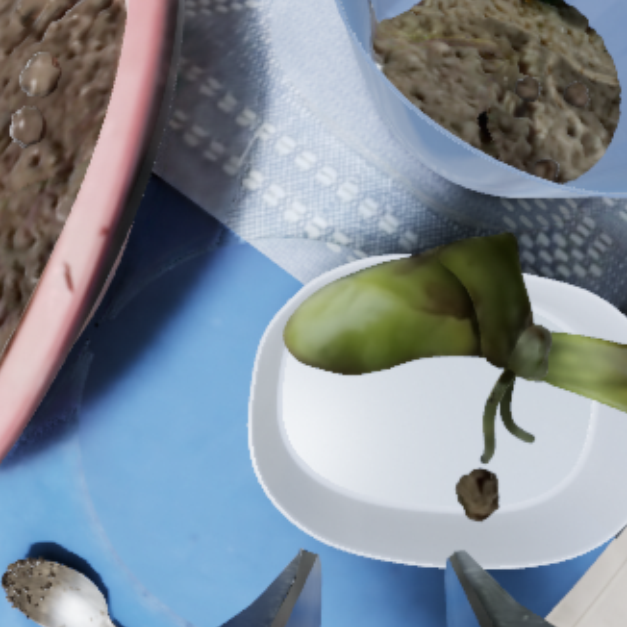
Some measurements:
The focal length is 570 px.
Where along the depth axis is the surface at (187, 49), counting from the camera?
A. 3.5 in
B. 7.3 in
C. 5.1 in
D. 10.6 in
D
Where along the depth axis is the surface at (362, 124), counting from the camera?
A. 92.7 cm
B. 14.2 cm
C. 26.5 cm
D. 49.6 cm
C
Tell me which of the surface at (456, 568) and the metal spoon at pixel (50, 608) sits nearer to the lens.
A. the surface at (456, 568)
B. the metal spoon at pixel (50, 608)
A
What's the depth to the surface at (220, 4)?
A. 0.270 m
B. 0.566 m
A
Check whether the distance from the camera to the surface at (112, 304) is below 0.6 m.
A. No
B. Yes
B
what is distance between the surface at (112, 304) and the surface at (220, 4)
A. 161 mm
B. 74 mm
A
